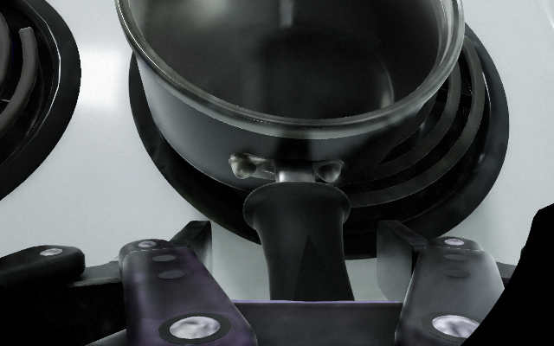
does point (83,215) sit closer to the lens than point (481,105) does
Yes.

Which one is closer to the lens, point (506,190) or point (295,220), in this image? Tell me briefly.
Point (295,220) is in front.

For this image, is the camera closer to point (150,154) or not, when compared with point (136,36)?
No.

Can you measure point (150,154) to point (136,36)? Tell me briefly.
About 8.2cm apart.

